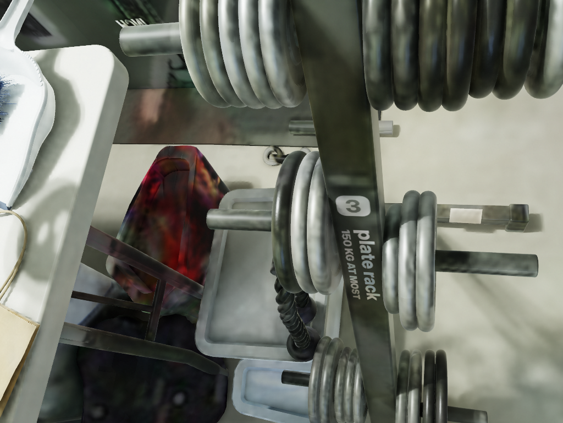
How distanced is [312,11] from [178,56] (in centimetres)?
133.3

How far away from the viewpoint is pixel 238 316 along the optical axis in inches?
40.12

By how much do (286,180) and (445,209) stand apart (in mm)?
876

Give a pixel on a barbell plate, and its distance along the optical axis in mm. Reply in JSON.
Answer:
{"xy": [302, 275], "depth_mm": 508}

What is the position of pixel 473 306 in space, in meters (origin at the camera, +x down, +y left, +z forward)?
(0.242, -0.488, 1.247)

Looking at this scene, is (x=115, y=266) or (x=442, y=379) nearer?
(x=442, y=379)

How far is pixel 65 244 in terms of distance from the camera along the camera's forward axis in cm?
58.8

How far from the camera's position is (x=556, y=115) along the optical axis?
136.5 centimetres

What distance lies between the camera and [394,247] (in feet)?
1.726

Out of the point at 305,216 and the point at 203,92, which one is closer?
the point at 203,92

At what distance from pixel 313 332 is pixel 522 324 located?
24.19 inches

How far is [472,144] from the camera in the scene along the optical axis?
4.602ft

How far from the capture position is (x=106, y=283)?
1272 mm

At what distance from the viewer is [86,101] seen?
0.657 m

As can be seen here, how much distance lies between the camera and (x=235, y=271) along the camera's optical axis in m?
1.056

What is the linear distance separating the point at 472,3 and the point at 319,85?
136mm

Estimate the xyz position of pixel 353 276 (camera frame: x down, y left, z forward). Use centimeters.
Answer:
(7.8, -8.7, 58.8)
